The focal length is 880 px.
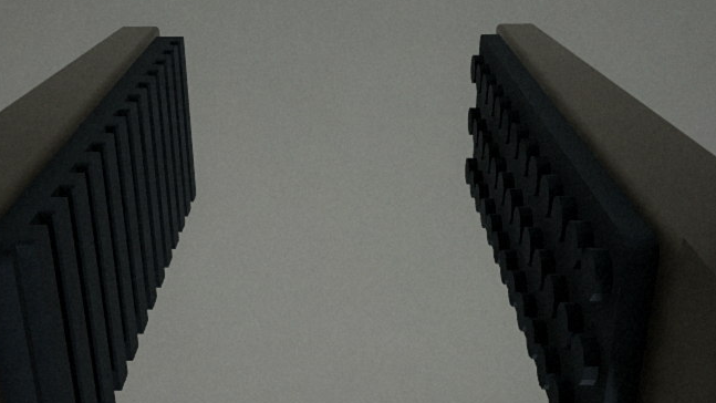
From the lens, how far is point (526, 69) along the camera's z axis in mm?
84

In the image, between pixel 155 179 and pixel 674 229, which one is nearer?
pixel 674 229

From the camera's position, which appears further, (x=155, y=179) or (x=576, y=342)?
(x=155, y=179)

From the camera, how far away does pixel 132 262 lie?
7.2cm

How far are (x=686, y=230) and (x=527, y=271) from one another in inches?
1.06

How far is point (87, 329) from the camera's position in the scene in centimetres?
6.0

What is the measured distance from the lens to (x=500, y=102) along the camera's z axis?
8.1 cm

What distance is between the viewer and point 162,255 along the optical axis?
8.4 cm

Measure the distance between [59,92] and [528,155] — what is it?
0.039 metres

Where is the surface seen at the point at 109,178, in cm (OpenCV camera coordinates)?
(-1.9, -0.2, 6.5)

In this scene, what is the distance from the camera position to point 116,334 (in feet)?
0.218

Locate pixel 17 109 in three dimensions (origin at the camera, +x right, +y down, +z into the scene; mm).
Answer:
(-27, -7, 69)

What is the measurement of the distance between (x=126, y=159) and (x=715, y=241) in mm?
45

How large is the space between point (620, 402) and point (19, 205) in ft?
0.126

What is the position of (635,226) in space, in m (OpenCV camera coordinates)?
(0.016, 0.001, 0.051)

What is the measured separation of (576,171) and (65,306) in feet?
0.113

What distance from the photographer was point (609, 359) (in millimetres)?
52

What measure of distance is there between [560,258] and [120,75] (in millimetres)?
43

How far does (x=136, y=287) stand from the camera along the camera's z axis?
0.073 m

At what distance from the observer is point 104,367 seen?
63 millimetres
